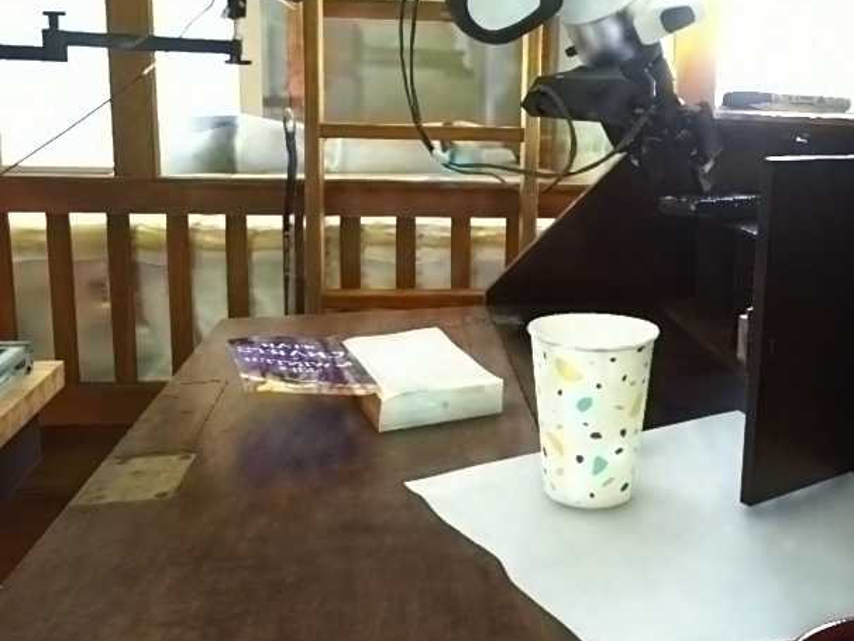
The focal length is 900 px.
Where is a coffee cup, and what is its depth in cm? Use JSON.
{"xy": [585, 405], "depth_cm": 56.0}
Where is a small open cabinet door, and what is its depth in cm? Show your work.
Location: (818, 369)
Edges: (803, 488), (835, 156)
Span in the image = √((835 − 803)² + (488 − 156)²) = 334 px
Real span ≈ 22.3 cm
Distance from the camera = focal length × real span ÷ span in the image = 900 × 22.3 ÷ 334 = 60.1 cm
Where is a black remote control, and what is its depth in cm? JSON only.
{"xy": [746, 200], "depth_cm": 100.6}
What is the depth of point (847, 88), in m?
1.296
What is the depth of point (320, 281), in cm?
154.4
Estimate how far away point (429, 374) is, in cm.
77.8
